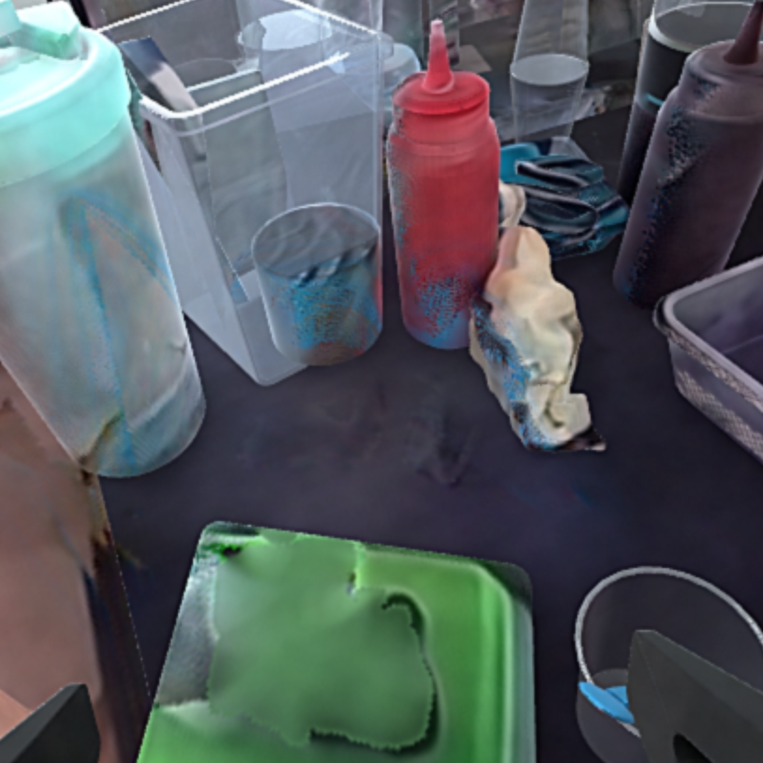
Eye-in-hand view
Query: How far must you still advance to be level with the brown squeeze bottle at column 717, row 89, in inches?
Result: The brown squeeze bottle at column 717, row 89: 11.7 inches.
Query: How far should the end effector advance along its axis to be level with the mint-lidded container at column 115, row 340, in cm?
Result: Looks like 24.1 centimetres.
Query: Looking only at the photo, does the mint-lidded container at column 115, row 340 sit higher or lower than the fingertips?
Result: In the photo, the mint-lidded container at column 115, row 340 appears higher than the fingertips.
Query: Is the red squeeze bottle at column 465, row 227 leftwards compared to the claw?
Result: No
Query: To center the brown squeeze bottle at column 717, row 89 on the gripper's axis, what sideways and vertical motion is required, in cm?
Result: Shift 20.4 centimetres right and 10.4 centimetres up.
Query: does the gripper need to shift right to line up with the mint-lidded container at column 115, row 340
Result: No
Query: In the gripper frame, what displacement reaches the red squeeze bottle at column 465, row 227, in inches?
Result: Go 3.0 inches right, 1.2 inches up and 11.9 inches forward.
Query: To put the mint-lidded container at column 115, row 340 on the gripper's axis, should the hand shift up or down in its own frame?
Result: It's down.
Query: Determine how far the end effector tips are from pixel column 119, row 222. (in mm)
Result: 257 millimetres, roughly.
